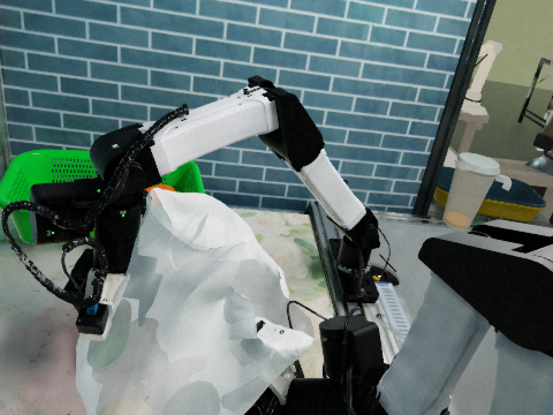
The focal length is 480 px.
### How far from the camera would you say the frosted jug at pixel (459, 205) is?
120.1 cm or so.

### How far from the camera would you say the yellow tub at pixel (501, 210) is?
130.9 cm or so.

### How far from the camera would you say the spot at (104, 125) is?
113.1 cm or so.

